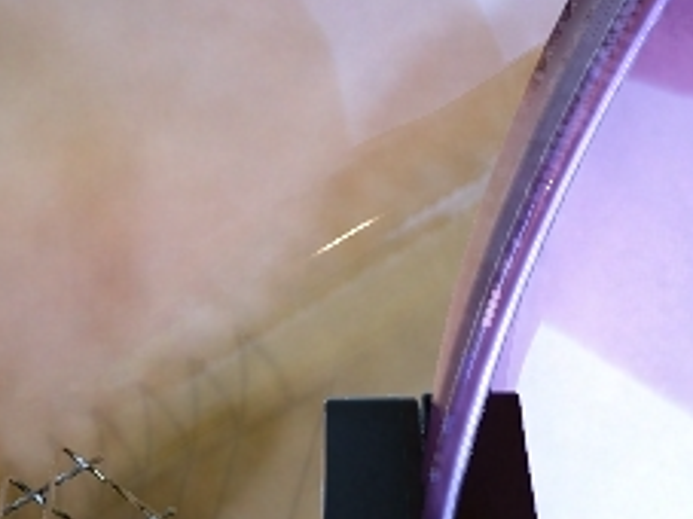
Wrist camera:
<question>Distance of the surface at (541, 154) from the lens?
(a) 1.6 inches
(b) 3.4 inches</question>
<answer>b</answer>
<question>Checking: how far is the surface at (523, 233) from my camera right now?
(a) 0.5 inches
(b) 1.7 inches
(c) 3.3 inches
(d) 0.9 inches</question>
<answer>c</answer>
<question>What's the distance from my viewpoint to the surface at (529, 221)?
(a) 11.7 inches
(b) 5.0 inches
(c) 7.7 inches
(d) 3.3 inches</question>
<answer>d</answer>
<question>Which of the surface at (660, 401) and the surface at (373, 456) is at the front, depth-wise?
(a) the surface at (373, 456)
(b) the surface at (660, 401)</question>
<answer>a</answer>
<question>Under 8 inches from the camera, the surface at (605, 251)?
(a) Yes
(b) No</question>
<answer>a</answer>
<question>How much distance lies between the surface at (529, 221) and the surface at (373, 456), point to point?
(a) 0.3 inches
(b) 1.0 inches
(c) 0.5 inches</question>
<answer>b</answer>
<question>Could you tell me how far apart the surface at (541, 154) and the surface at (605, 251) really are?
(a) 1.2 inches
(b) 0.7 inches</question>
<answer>a</answer>
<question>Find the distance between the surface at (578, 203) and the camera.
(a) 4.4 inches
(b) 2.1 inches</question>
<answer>a</answer>
